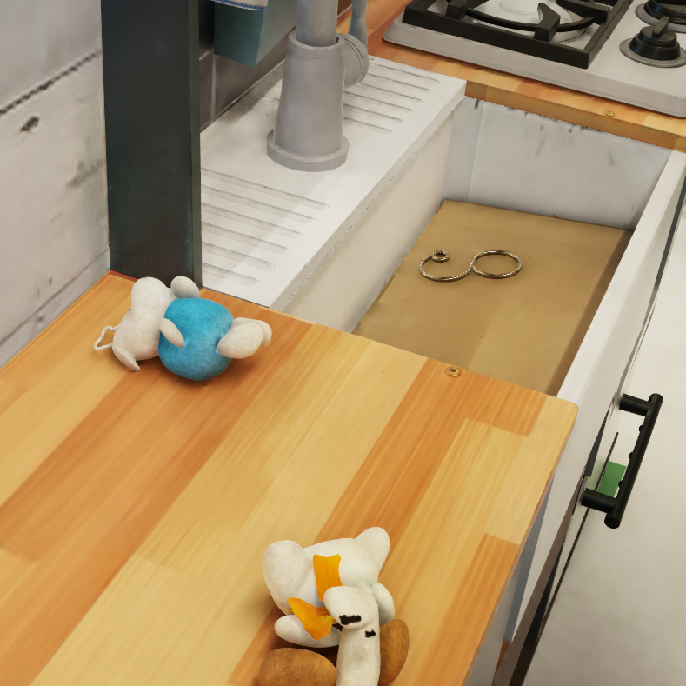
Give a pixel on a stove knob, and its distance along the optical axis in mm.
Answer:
(654, 48), 914 mm

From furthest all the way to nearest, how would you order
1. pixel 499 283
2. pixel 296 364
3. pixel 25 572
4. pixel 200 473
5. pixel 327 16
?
1. pixel 499 283
2. pixel 327 16
3. pixel 296 364
4. pixel 200 473
5. pixel 25 572

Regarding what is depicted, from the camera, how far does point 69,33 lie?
0.562 m

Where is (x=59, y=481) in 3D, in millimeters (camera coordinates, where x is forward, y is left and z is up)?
(529, 117, -57)

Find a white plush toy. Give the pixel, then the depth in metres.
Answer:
(317, 597), 0.460 metres

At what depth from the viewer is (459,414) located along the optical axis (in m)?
0.590

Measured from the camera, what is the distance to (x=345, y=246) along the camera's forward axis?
30.32 inches

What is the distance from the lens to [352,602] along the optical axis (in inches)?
17.43

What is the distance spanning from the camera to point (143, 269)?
0.651 meters

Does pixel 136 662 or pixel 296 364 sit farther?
pixel 296 364

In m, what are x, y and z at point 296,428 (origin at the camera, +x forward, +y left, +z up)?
(0.571, 0.021, -0.038)

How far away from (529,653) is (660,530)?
314 mm

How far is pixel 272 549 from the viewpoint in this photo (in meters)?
0.456

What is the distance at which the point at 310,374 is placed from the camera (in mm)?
604

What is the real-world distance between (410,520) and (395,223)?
0.363 metres

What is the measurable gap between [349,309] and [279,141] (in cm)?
11.8

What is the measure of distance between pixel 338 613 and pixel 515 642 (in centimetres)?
43.5

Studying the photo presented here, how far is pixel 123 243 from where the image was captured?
0.648 m

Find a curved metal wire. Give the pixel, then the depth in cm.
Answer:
[424, 274], 86.5 cm
